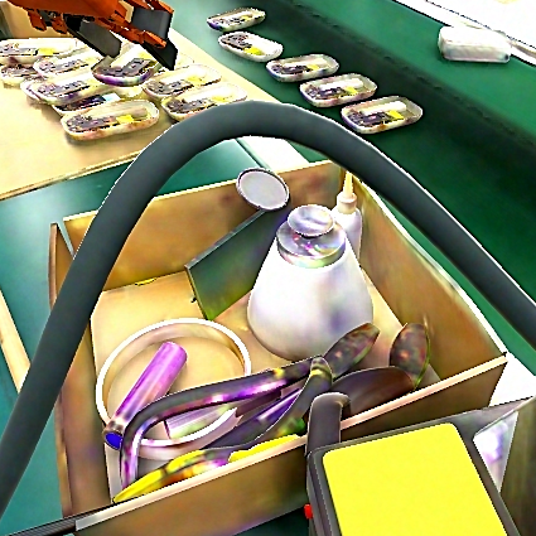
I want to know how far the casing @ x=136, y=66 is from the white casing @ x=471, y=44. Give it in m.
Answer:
I get 0.43 meters.
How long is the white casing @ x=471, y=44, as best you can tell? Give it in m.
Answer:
It's 0.10 meters long.
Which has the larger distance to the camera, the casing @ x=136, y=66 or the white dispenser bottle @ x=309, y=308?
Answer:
The casing lies farther out.
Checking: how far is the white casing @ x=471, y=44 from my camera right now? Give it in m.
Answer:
The depth is 0.72 meters.
